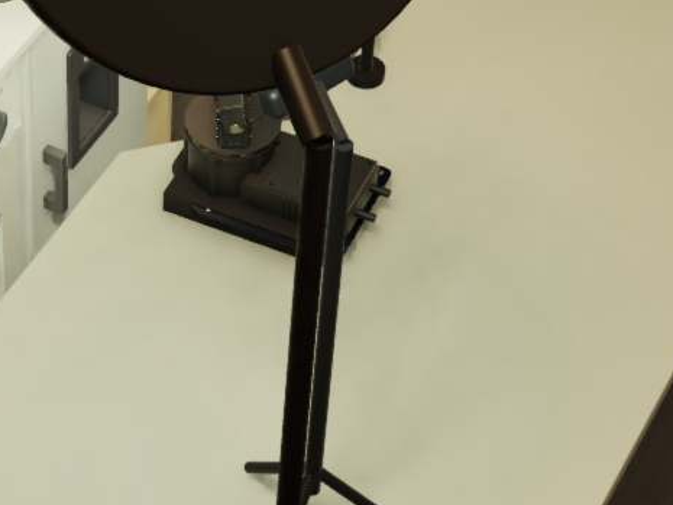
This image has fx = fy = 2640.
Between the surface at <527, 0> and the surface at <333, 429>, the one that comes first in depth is the surface at <333, 429>.
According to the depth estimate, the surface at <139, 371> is two hundred sixty-one centimetres from the camera.
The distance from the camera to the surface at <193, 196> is two hundred seventy-five centimetres.
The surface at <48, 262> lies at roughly two hundred seventy-one centimetres from the camera.
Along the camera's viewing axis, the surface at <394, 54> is two hundred ninety-six centimetres out.
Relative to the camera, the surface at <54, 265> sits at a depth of two hundred seventy centimetres.
